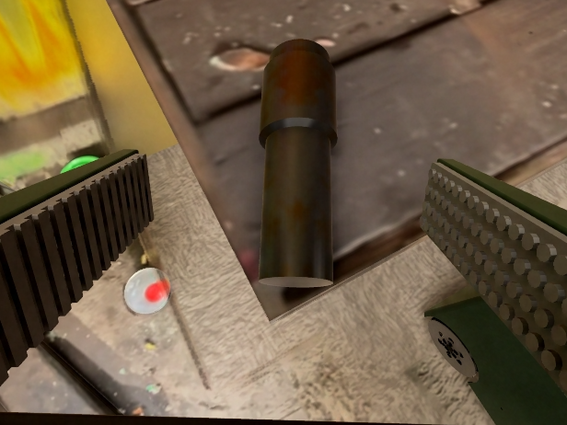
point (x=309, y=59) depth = 0.142 m.
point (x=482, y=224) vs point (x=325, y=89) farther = Point (x=325, y=89).
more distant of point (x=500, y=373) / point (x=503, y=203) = Point (x=500, y=373).
